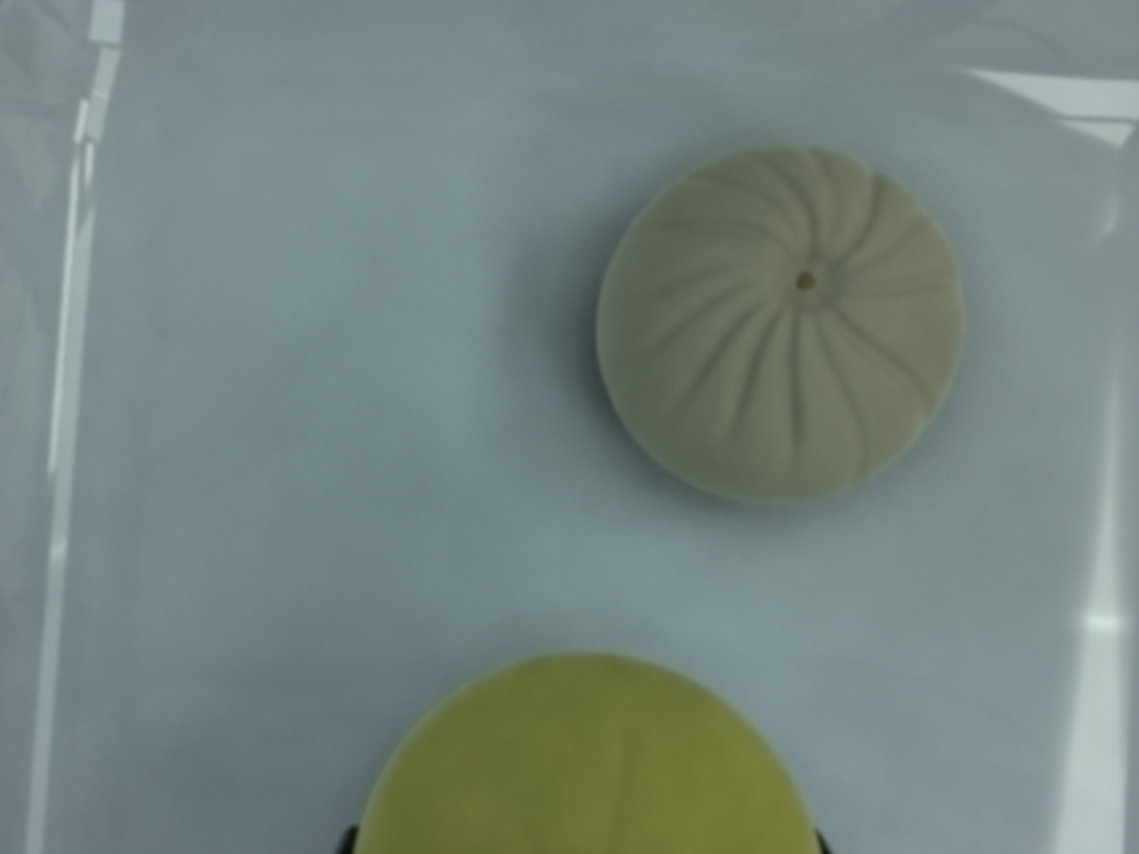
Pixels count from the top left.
The beige steamed bun at 740,345 has a width of 2.0 inches.
The image puts the beige steamed bun at 740,345 at a depth of 4.9 inches.
